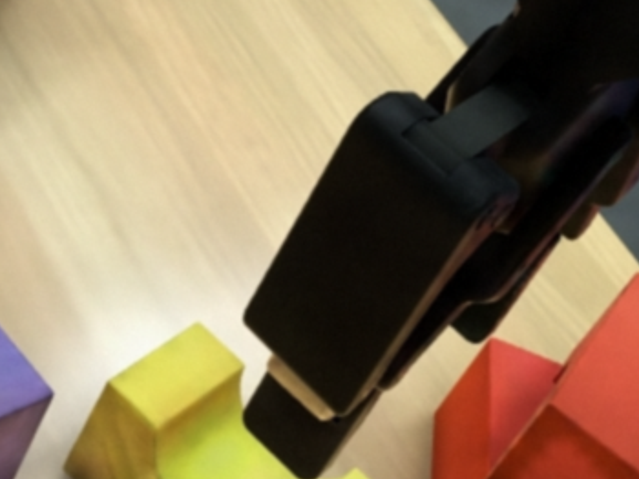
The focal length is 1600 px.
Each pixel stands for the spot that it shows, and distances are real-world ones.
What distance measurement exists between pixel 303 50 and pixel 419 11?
0.07 m

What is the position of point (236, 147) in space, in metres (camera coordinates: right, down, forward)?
(-0.028, -0.031, 0.545)

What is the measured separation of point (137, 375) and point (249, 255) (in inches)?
4.50

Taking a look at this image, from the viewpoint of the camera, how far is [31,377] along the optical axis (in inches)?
15.20

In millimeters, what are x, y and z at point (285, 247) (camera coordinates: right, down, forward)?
(-6, 1, 280)

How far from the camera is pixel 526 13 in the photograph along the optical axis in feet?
0.90

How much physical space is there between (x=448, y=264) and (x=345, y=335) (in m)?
0.03

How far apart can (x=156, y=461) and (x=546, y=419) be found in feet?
0.33

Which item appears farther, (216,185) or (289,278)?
(216,185)

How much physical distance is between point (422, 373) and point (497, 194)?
0.823ft

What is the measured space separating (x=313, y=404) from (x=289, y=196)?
23.3cm

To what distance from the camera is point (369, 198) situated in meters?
0.26

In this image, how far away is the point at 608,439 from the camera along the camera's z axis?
0.40 meters

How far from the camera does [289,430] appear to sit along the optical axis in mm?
335

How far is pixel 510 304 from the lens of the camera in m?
0.39

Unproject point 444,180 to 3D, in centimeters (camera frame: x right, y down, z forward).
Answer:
(2.0, -0.9, 25.7)

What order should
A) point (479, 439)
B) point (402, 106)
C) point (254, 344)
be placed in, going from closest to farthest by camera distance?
point (402, 106), point (479, 439), point (254, 344)

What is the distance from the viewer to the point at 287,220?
1.737 ft

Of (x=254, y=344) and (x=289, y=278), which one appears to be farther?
(x=254, y=344)

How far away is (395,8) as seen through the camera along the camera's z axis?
0.65 metres

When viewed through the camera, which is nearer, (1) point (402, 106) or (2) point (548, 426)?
(1) point (402, 106)

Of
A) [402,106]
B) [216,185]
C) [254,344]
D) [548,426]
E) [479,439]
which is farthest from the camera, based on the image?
[216,185]

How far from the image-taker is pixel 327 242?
0.898 feet
